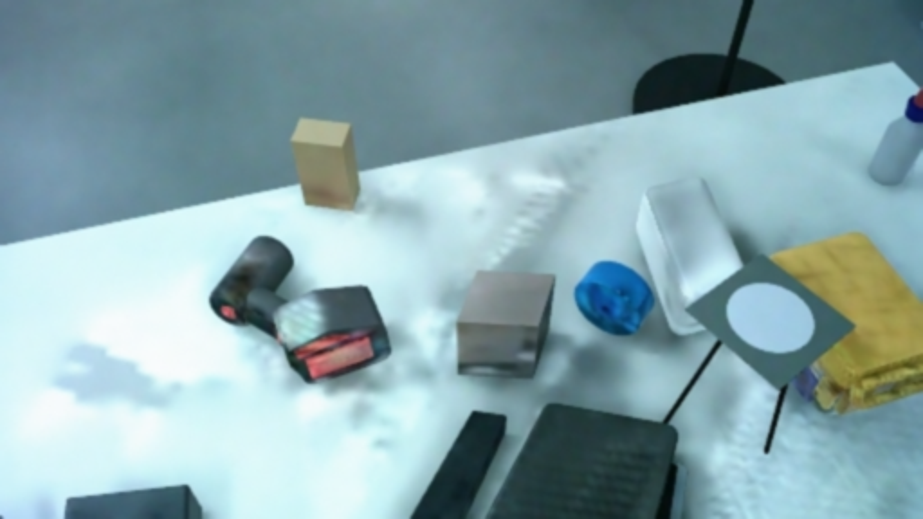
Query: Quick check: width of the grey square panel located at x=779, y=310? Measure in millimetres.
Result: 111 millimetres
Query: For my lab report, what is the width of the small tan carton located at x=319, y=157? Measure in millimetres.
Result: 71 millimetres
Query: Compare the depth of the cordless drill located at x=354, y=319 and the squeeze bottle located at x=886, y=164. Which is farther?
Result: the squeeze bottle
